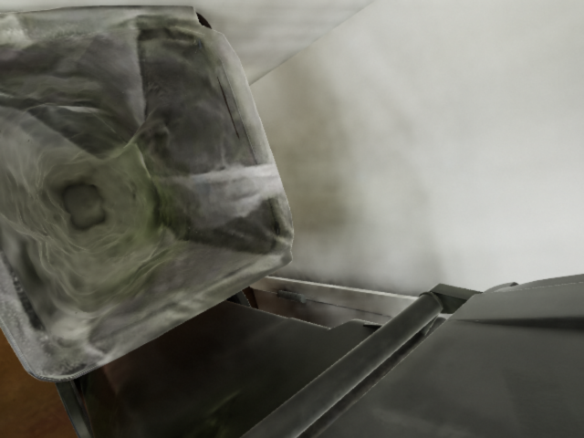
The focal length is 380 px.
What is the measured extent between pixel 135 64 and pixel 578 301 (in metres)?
0.54

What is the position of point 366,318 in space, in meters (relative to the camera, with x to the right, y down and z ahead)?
(0.177, 0.235, 0.893)

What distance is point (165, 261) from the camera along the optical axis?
584mm

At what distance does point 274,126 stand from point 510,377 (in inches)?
31.40

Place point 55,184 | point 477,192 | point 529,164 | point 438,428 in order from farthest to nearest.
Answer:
1. point 55,184
2. point 477,192
3. point 529,164
4. point 438,428

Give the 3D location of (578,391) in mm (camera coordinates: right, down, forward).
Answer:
(180, 109, 236)

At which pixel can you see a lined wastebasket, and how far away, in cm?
(100, 263), 71.4 cm

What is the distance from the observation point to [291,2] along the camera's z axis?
1.817 ft

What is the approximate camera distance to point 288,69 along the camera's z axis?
2.808 ft

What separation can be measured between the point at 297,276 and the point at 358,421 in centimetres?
79.8

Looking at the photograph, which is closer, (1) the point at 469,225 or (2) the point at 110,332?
(2) the point at 110,332

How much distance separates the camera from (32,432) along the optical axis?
94.5cm

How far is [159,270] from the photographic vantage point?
550mm

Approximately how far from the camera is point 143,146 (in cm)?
72.3

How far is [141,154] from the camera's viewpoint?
0.74 m

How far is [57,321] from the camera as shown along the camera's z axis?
1.413 ft

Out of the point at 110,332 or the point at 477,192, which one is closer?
the point at 110,332

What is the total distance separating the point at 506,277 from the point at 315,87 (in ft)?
1.71
